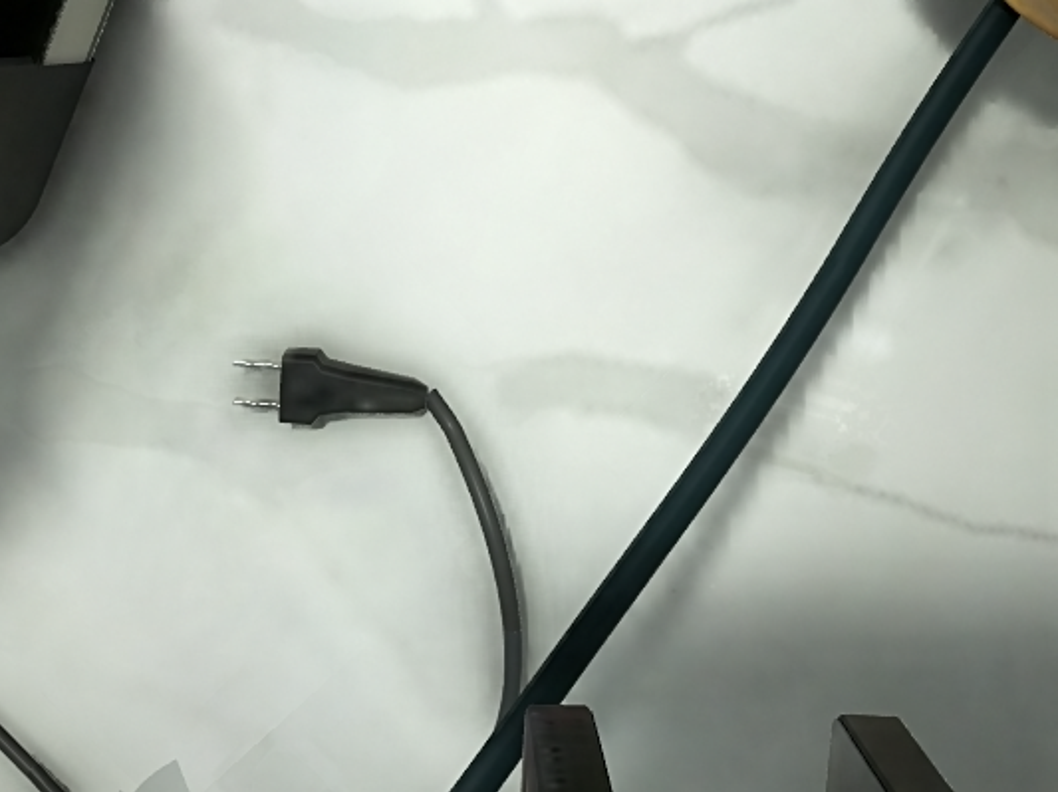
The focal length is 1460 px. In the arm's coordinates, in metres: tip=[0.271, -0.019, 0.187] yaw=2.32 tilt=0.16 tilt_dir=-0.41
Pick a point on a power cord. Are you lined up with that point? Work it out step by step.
Power cord: at (969, 60)
Going straight down, the gripper lands at: (673, 311)
Offset right in the picture ≈ 0.064 m
Offset up in the picture ≈ 0.077 m
Picture right, in the arm's axes = (cos(yaw), sin(yaw)) = (cos(2.32), sin(2.32)) = (-0.681, 0.732)
Picture up, in the arm's axes = (-sin(yaw), cos(yaw)) = (-0.732, -0.681)
Move = offset right · picture right + offset up · picture up = 0.064 · (-0.681, 0.732) + 0.077 · (-0.732, -0.681) = (-0.100, -0.006) m
Goal = tip + move = (0.271, -0.019) + (-0.100, -0.006) = (0.171, -0.025) m
Distance to move = √((-0.100)² + (-0.006)²) = 0.100 m
Lined up (within 0.02 m)? 0.100 ≥ 0.02, so no
